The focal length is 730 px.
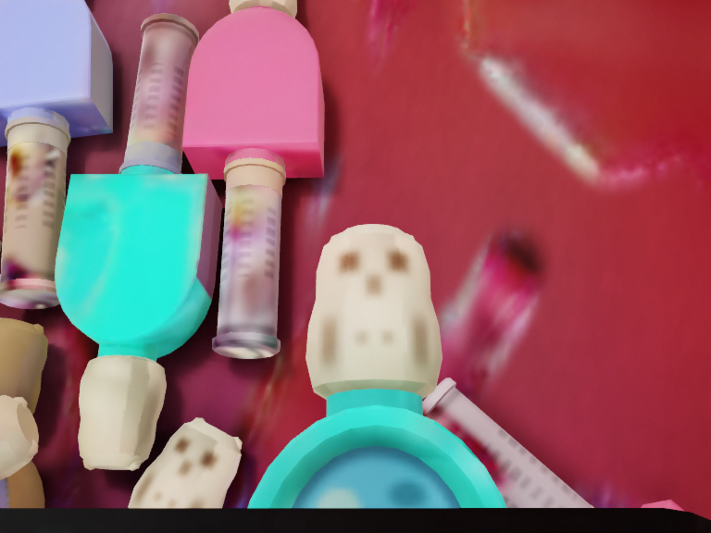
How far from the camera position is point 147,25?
292mm

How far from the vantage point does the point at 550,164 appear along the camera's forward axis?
0.287 m

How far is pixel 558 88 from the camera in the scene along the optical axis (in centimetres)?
29.9

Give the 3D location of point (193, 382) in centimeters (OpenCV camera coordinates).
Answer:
(-5.8, 4.1, 26.0)

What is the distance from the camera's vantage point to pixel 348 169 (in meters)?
0.289

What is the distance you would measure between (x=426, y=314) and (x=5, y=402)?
0.138 m

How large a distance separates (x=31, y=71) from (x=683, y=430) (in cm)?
26.9

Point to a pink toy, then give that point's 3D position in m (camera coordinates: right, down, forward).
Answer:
[261,108], at (-0.034, -0.058, 0.270)

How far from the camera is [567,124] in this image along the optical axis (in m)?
0.293

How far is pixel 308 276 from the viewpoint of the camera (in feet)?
0.897

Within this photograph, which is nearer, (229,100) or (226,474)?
(226,474)

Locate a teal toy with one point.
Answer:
[161,285]

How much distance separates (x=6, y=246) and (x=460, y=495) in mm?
195

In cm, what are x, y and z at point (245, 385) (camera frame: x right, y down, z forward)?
(-3.9, 4.2, 25.9)

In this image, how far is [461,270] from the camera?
0.272 meters

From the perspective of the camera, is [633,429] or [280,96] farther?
[280,96]

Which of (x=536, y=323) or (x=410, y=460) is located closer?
(x=410, y=460)

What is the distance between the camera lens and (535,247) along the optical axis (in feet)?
0.900

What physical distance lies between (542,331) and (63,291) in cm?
16.6
